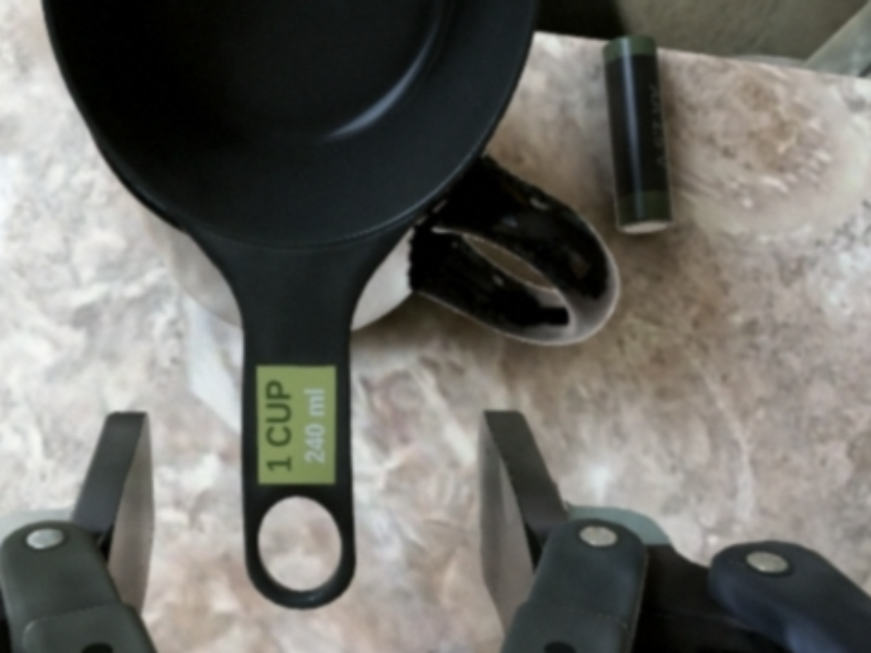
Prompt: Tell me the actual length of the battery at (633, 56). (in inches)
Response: 2.0 inches

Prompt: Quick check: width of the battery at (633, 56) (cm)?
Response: 1.4 centimeters

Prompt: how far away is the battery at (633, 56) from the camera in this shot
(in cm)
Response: 30.8 centimeters

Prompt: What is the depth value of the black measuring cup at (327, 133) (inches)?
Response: 9.4 inches

